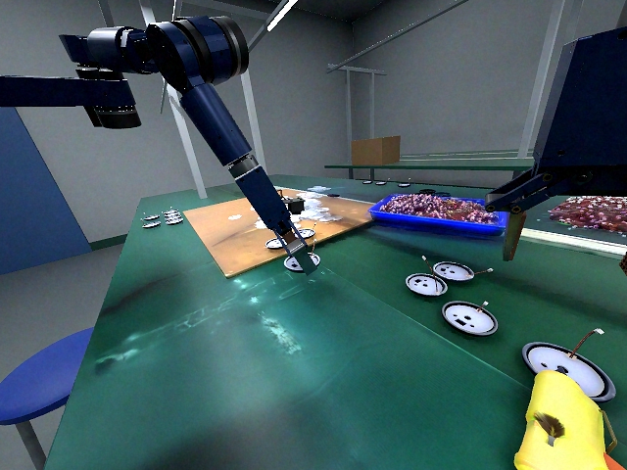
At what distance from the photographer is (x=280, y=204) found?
310mm

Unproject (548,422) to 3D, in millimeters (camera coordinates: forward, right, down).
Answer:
(177, 192, 154)

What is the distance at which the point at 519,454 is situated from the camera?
0.161 meters

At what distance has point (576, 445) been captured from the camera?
6.22 inches

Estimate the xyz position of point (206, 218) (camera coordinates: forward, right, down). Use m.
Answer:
(0.948, -0.469, -0.071)

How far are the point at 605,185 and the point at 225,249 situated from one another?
65.4 centimetres

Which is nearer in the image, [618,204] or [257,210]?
[257,210]

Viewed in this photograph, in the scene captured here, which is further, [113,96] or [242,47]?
[113,96]

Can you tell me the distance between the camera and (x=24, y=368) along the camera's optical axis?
66.3 cm

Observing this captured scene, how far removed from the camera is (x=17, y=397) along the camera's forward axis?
579 millimetres

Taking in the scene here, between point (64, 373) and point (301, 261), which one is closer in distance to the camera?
point (301, 261)

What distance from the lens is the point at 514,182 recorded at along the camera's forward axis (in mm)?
212

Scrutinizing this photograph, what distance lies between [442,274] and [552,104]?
309 millimetres

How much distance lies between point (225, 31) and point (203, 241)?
0.558m

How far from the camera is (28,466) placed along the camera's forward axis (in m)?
0.810

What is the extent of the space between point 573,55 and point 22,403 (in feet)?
3.789

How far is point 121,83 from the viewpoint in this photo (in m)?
0.453
